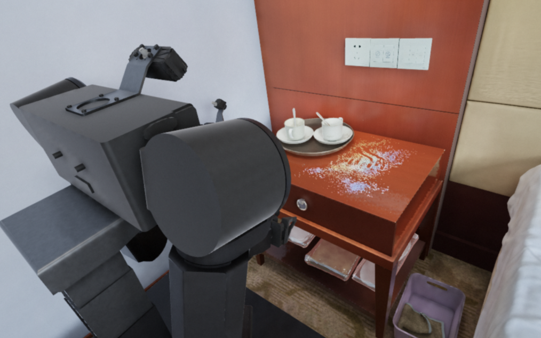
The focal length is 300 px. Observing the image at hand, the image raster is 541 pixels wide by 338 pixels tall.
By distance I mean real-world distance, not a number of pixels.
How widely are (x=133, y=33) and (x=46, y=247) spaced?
70.7cm

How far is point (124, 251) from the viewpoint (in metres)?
0.77

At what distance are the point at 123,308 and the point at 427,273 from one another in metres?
1.09

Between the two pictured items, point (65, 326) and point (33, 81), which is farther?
point (65, 326)

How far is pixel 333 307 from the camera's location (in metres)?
1.07

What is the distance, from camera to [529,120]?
0.83m

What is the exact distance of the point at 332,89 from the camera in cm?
111.6

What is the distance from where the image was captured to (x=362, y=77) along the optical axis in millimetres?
1018

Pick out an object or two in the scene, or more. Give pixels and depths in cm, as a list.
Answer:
- nightstand [318, 212]: 87.2 cm
- purple basket [422, 300]: 104.8 cm
- white cup [299, 131]: 106.3 cm

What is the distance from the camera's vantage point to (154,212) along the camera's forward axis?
31.7 centimetres

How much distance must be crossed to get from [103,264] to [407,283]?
949 mm

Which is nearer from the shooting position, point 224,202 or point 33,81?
point 224,202

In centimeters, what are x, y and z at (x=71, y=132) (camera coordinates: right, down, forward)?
(-21.7, -4.0, 33.0)

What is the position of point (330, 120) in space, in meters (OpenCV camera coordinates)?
(0.212, -0.173, 1.073)

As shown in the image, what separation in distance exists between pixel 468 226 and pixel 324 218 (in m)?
0.61

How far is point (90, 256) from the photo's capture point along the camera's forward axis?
0.36m

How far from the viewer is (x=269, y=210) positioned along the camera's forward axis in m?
0.31

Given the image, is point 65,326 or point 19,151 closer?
point 19,151
